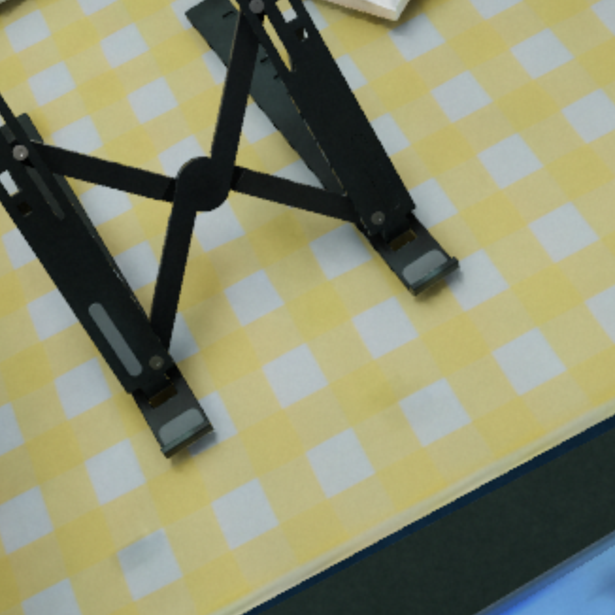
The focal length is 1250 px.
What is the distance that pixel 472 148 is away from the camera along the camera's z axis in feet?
2.326

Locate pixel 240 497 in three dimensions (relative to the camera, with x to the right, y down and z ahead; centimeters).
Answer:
(-3.4, 9.5, 64.2)

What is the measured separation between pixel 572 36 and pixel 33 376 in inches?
14.51

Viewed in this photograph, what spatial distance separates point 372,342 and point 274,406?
0.203 ft

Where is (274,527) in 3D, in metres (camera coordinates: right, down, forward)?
(-0.017, 0.108, 0.631)

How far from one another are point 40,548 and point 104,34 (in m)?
0.344

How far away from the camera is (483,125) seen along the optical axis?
2.344 ft

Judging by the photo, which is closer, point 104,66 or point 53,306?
point 53,306

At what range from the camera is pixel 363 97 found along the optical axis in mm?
742

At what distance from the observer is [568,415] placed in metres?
0.626

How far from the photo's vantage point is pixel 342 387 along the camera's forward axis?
2.159 feet

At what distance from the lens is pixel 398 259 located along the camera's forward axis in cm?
67.7

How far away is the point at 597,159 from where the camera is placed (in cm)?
68.9

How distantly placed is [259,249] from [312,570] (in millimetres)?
185

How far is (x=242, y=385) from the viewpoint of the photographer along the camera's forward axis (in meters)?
0.671

